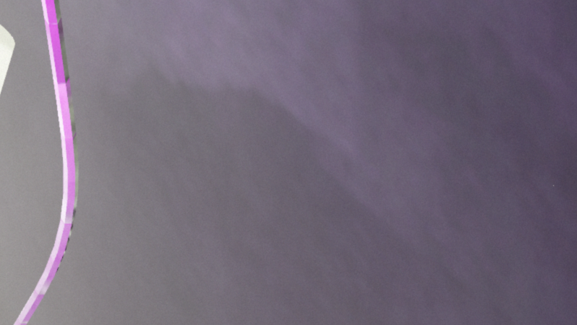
[request] Compute the depth of point (66, 239) in camera coordinates.
Options: 79.1 cm | 55.6 cm
[reply] 79.1 cm
[request] Are the camera and point (58, 234) separated by more than 40 cm?
Options: Yes | No
[reply] Yes
[request] What's the distance from my viewpoint to point (65, 110)?
Options: 33.0 cm | 69.0 cm
[reply] 69.0 cm
[request] Looking at this photo, what's the depth of point (42, 293)?
Options: 134.6 cm | 84.5 cm | 341.9 cm | 214.5 cm
[reply] 84.5 cm
[request] Estimate the real-world distance between point (66, 239) and point (58, 234).
[reply] 0.3 cm
